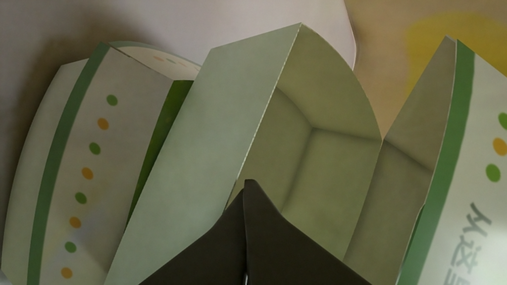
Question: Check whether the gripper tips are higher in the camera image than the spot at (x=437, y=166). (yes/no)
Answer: no

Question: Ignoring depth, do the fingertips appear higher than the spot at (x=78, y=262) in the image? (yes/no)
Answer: yes

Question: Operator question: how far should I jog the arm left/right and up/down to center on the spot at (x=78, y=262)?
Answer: 6.3 cm left; 3.7 cm down

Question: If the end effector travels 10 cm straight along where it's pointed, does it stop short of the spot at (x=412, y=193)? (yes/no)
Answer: no

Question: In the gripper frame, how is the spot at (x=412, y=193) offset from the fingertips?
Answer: 8.3 cm right; 4.7 cm down; 6.8 cm forward

